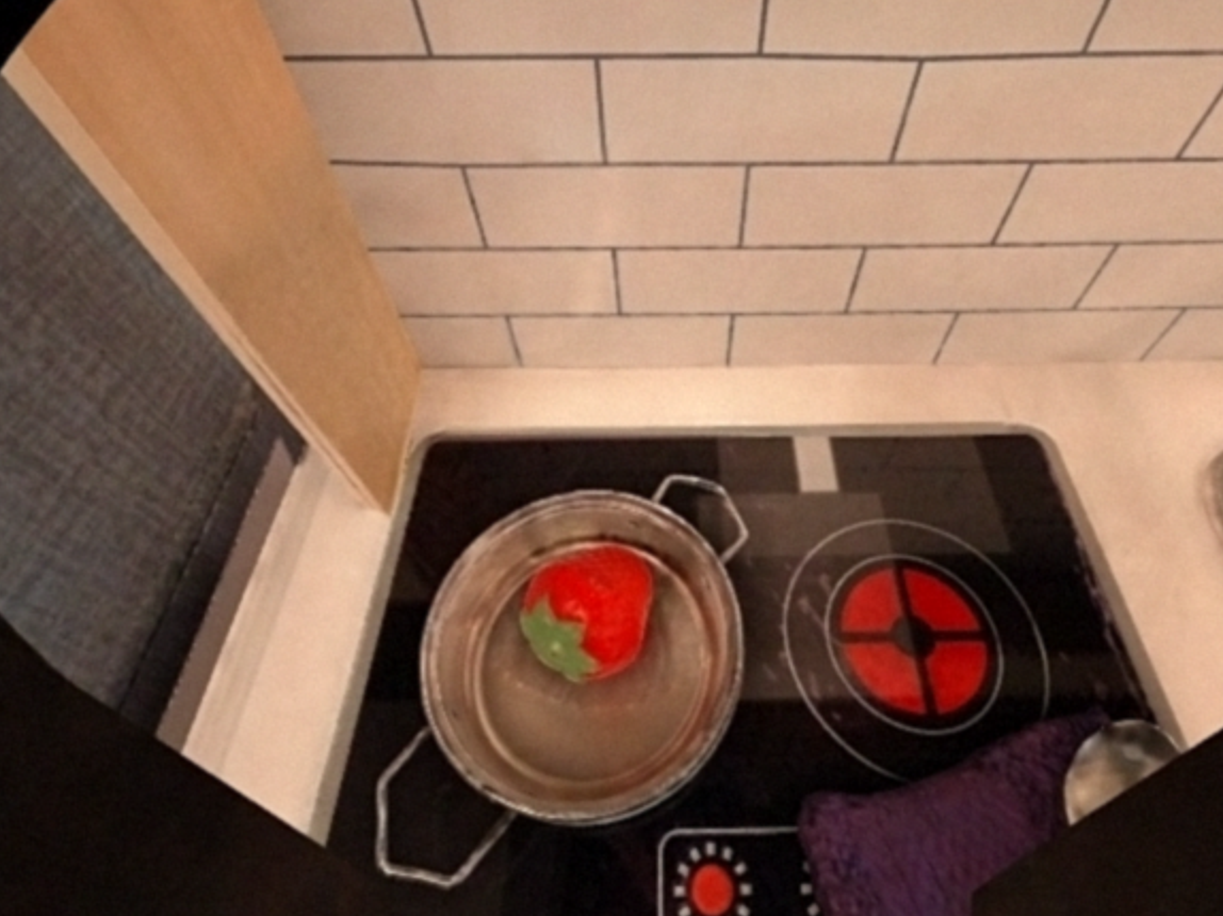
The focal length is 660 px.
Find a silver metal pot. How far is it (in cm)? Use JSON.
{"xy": [591, 763], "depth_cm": 21.0}
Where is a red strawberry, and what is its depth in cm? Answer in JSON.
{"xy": [563, 614], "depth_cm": 20.1}
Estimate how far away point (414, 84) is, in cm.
20.4
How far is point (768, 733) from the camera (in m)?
0.22
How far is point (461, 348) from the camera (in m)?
0.30
